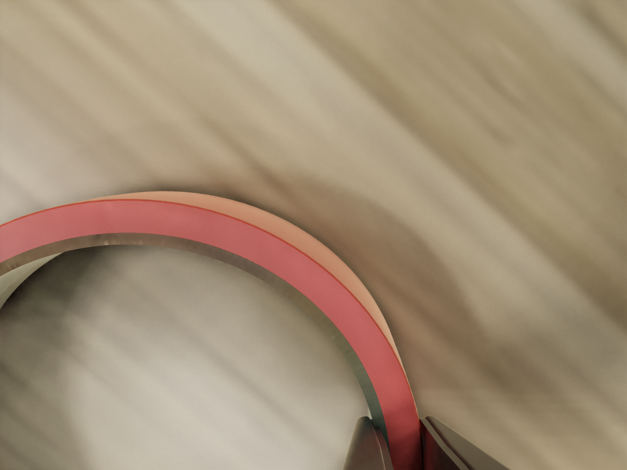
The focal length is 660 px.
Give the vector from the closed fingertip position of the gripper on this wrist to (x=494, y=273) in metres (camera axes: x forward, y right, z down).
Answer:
(0.011, 0.021, -0.027)

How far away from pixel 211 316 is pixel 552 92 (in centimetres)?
7.6

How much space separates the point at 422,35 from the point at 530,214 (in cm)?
3.8

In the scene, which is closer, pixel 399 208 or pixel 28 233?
pixel 28 233

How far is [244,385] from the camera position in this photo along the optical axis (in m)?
0.130

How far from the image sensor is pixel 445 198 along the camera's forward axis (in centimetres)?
12.2

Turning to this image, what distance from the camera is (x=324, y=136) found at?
12.1 cm

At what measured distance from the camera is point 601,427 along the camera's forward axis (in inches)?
5.09

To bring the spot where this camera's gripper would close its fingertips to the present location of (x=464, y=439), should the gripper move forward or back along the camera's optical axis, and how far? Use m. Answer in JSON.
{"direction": "back", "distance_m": 0.020}

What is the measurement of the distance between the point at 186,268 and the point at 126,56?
4.1 centimetres

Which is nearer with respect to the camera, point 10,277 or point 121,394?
point 10,277

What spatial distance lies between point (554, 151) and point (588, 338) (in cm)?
3.7

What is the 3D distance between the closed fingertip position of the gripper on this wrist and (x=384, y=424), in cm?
1.1

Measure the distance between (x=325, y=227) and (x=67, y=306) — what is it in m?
0.052

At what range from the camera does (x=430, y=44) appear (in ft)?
0.386

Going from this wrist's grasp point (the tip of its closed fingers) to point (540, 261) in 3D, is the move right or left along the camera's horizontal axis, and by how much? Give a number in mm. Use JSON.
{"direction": "right", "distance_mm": 29}

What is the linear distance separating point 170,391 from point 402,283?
0.165 feet

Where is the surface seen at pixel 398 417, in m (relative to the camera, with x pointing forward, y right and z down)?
(0.104, 0.013, 0.029)

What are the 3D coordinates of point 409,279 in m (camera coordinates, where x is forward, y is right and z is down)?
(0.125, 0.018, 0.009)

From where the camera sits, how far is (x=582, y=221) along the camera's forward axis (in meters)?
0.122

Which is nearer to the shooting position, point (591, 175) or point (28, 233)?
point (28, 233)

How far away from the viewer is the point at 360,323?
0.101 metres

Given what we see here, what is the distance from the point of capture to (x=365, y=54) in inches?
4.66

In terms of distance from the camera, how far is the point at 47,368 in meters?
0.130

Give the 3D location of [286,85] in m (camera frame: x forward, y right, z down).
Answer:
(0.120, -0.005, -0.027)
